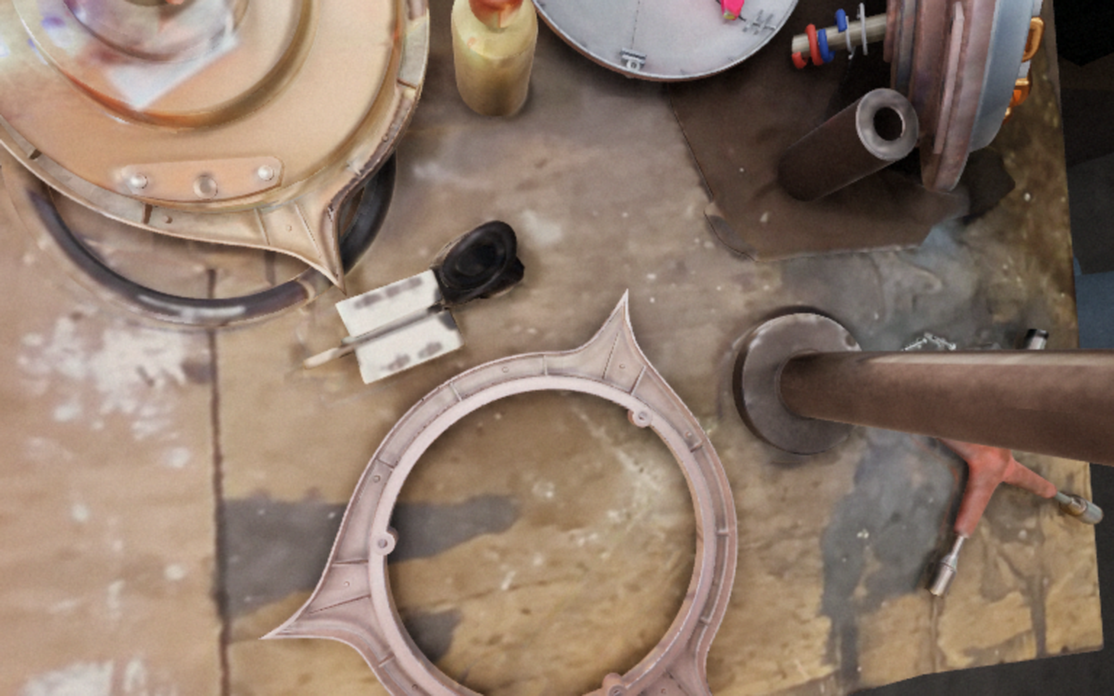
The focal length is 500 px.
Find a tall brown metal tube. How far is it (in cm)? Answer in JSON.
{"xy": [1043, 406], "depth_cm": 17.6}
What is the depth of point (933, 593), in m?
0.35
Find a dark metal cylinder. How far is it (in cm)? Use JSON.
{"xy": [871, 141], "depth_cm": 27.5}
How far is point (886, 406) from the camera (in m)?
0.24
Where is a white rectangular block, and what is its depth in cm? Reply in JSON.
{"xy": [415, 328], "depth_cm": 28.0}
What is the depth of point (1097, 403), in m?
0.16
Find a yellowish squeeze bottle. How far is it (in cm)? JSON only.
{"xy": [504, 70], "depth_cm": 26.5}
